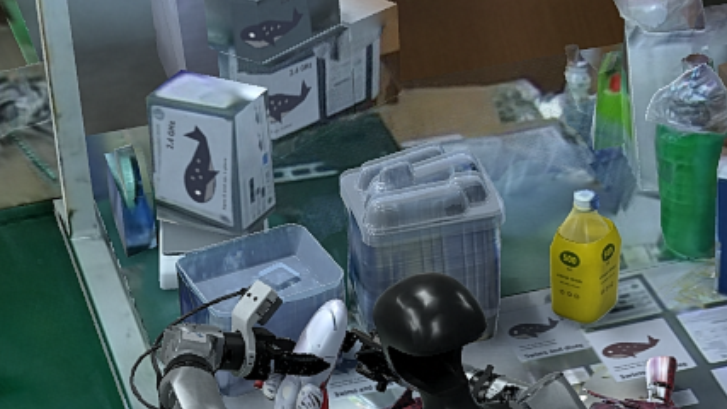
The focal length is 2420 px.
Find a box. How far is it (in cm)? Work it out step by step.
Location: (225, 137)
Edge pixels: (205, 75), (216, 233)
Size in the image = sqrt((216 - 205)**2 + (233 - 75)**2) = 158 px
Real size ~ 24.3 cm
Distance = focal length * real size / size in the image = 2420 * 24.3 / 158 = 372.2 cm
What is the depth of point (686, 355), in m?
3.516
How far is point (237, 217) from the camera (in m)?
3.690
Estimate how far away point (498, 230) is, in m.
3.462
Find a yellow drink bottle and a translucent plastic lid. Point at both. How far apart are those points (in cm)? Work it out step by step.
Yellow drink bottle: at (574, 242), depth ~ 351.8 cm
Translucent plastic lid: at (389, 193), depth ~ 341.7 cm
Difference in the image plane ~ 27.7 cm
Depth difference = 351.8 - 341.7 = 10.1 cm
Distance = sqrt(difference in the image plane**2 + depth difference**2) = sqrt(27.7**2 + 10.1**2) = 29.5 cm
